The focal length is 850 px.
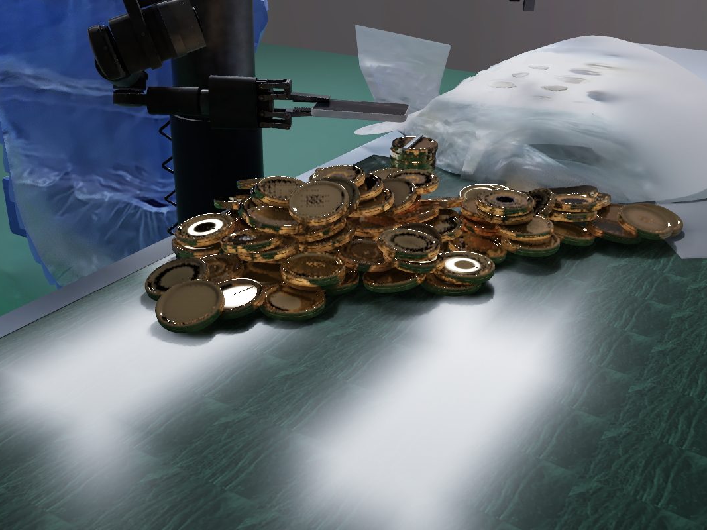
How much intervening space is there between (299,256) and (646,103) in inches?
31.79

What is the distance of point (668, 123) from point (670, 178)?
17.8 centimetres

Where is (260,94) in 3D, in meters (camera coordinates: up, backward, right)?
(0.295, -1.477, -0.160)

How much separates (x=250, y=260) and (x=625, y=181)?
0.62 m

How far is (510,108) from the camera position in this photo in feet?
4.67

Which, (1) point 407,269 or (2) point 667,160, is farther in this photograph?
(2) point 667,160

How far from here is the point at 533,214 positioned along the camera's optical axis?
3.681ft

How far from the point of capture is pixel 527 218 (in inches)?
43.06

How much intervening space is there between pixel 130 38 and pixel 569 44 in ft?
4.24

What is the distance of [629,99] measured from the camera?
150.2 cm

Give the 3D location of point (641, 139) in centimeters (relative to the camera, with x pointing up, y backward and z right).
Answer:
(20.2, -136.6, 46.3)

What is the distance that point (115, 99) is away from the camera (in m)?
1.47

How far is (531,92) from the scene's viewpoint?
5.035ft

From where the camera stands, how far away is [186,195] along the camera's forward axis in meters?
1.67

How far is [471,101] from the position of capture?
1482 millimetres

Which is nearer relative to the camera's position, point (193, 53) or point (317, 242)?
point (317, 242)

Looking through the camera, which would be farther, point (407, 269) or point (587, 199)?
point (587, 199)
